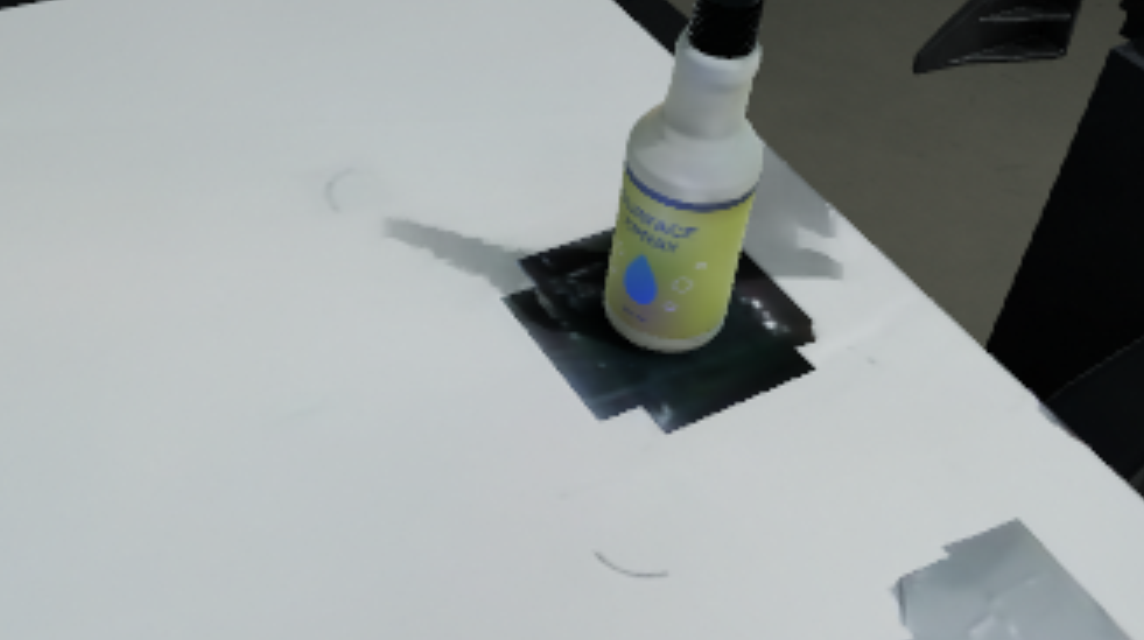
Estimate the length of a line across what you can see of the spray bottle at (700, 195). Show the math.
Actual size ~ 6.6 cm
Edges: (622, 184), (751, 203)
Size in pixels = sqrt((751 - 622)**2 + (203 - 184)**2) = 130 px
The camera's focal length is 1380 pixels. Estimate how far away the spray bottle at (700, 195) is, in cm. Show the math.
Distance from the camera = focal length * actual size / size in pixels = 1380 * 6.6 / 130 = 70.1 cm
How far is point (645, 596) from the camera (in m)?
0.645
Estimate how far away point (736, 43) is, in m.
0.650
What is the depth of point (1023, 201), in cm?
215.0
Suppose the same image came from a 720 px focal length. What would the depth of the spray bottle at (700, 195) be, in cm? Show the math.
Distance from the camera = focal length * actual size / size in pixels = 720 * 6.6 / 130 = 36.6 cm
